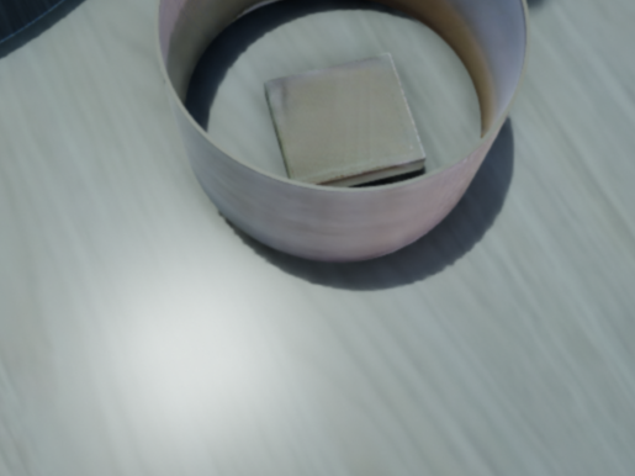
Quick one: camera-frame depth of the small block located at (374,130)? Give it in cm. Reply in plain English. From the viewpoint of this photo, the small block located at (374,130) is 28.5 centimetres away.
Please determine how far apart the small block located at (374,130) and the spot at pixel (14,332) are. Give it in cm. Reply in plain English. The real-world distance between the small block located at (374,130) and the spot at pixel (14,332) is approximately 14.2 centimetres.
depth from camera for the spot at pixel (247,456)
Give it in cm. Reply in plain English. The spot at pixel (247,456) appears at a camera distance of 25.9 centimetres.
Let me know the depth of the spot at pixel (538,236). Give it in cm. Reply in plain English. The spot at pixel (538,236) appears at a camera distance of 28.6 centimetres.
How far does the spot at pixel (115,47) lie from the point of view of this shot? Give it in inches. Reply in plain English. Relative to the camera, the spot at pixel (115,47) sits at a depth of 12.1 inches.
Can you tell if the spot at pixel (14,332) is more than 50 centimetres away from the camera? no
